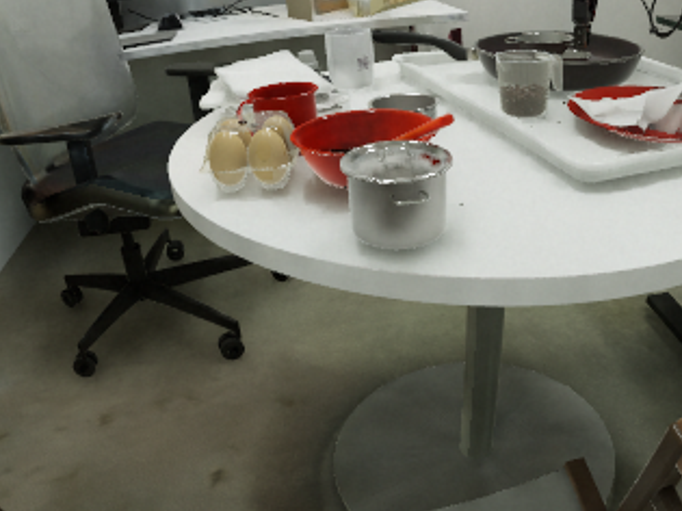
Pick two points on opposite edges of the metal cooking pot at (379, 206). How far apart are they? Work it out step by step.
Real span ≈ 8.3 cm
Opposite edges: (351, 213), (445, 205)
Span in the image = √((445 - 351)² + (213 - 205)²) = 94 px
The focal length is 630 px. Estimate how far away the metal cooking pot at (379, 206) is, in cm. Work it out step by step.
Distance = focal length · real span / span in the image = 630 · 8.3 / 94 = 55.6 cm
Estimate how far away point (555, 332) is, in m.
1.510
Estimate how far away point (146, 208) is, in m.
1.331
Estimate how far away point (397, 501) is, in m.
1.081
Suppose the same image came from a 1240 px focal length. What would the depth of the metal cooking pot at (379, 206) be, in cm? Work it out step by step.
Distance = focal length · real span / span in the image = 1240 · 8.3 / 94 = 109.5 cm
